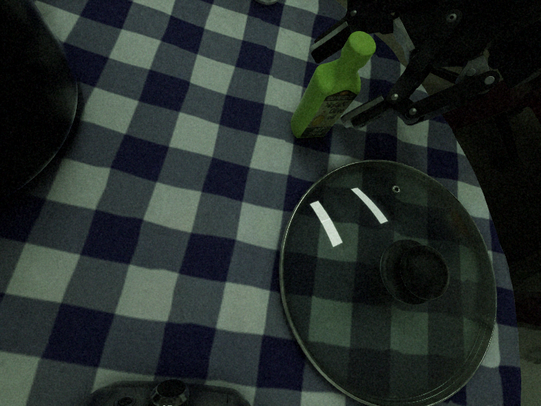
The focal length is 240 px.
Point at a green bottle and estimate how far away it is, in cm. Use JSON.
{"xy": [336, 84], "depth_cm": 19.9}
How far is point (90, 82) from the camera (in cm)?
25.2
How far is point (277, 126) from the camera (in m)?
0.280
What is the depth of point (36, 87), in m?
0.179
